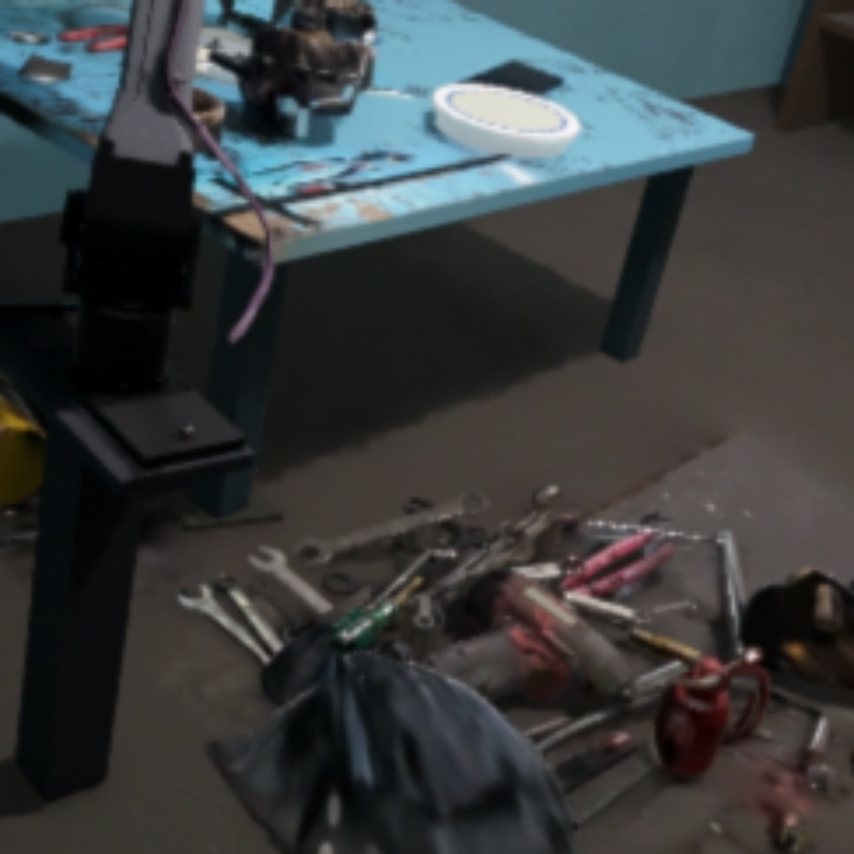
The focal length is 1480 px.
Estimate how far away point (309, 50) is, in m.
1.515
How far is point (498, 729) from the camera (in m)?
1.246
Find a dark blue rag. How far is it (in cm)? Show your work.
Pixel: (355, 740)
Opposite edges: (217, 738), (573, 830)
Apparent size = √((573 - 217)² + (830 - 738)²) = 368 px
Real size ≈ 31.1 cm
Distance = focal length × real size / apparent size = 1480 × 31.1 / 368 = 125.1 cm
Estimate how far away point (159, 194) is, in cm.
96.7
